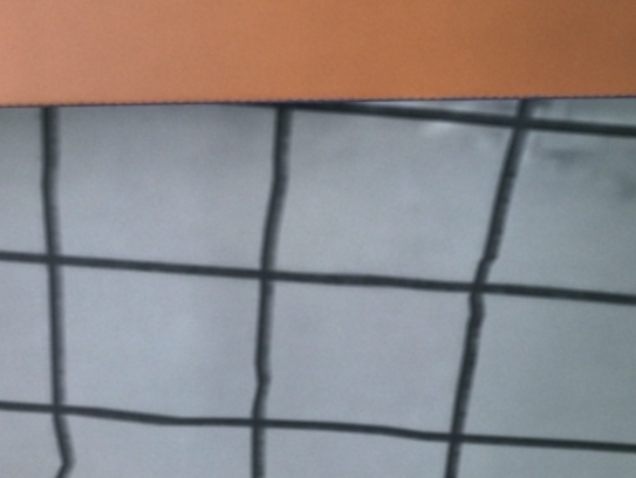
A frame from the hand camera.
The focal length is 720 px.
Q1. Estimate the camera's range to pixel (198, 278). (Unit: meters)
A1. 0.158 m

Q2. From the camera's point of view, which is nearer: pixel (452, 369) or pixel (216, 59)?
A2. pixel (216, 59)

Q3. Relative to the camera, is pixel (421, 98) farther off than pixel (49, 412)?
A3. no

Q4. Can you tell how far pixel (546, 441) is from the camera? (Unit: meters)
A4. 0.172 m

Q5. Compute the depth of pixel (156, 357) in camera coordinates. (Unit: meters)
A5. 0.164 m

